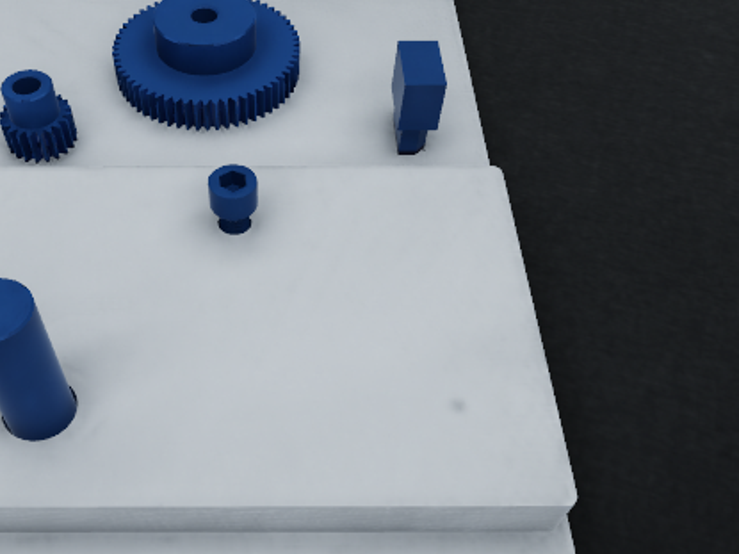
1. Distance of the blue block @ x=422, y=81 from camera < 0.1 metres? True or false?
False.
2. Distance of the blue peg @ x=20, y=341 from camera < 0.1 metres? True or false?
False.
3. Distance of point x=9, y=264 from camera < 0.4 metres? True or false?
True.
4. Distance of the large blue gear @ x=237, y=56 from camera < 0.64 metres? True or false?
True.
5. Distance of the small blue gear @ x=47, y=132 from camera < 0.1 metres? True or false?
False.
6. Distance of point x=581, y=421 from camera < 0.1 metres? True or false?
False.
